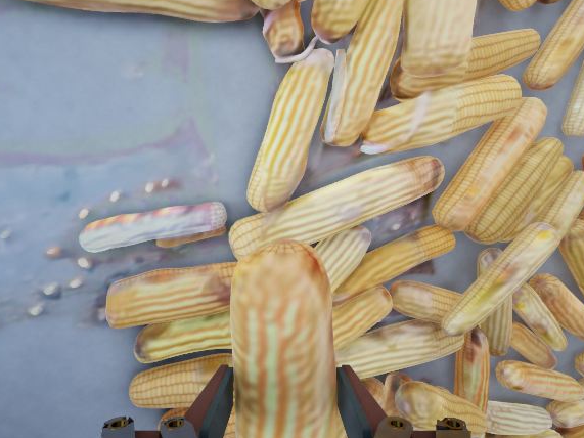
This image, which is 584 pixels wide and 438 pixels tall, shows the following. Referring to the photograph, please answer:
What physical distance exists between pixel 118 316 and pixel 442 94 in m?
0.363

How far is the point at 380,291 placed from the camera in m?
0.381

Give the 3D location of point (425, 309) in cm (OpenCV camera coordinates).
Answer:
(15.9, 10.8, 39.9)

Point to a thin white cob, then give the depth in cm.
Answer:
(137,224), 28.1 cm

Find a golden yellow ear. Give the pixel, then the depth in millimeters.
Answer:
(421, 248), 382 millimeters

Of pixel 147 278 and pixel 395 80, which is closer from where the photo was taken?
pixel 147 278

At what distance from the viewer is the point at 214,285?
11.57 inches

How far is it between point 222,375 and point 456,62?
0.977 ft

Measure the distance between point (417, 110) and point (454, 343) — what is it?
0.289 meters

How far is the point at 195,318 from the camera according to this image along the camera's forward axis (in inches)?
12.41

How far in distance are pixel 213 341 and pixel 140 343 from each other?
6.4 centimetres

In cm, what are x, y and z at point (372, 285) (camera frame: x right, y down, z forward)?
(9.0, 7.3, 37.2)

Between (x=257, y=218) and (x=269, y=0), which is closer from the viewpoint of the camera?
(x=269, y=0)

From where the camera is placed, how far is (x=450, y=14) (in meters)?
0.270

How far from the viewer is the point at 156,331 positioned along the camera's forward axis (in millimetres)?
303

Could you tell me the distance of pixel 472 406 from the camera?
16.67 inches

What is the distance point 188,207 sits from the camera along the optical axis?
30.1 cm

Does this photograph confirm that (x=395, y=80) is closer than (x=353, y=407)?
No

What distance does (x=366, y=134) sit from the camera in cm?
32.9
